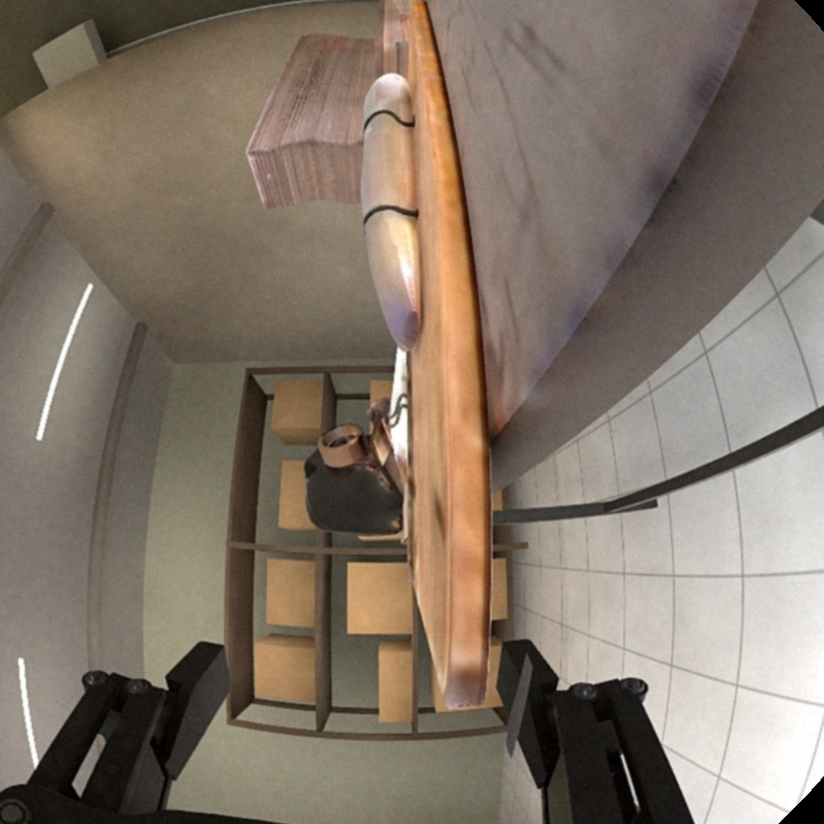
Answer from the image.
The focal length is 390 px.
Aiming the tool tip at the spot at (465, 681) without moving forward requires 0.03 m right and 0.03 m down.
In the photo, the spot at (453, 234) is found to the right of the gripper.
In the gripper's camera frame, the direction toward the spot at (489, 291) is up.
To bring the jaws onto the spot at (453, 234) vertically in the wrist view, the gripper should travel 0.14 m up.
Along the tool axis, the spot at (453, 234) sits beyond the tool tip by 0.06 m.
